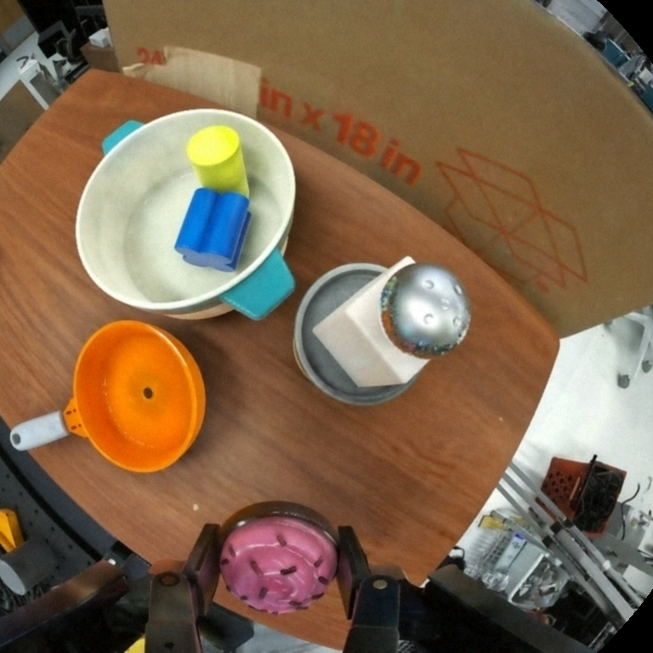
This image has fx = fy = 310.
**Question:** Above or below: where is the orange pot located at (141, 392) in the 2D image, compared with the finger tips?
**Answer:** above

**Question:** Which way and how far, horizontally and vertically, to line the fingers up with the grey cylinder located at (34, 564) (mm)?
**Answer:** left by 243; down by 133

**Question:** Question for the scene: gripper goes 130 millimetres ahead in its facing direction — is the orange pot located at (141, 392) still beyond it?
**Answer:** nope

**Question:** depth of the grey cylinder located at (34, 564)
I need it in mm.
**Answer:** 163

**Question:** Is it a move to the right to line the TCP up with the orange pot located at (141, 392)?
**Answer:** nope

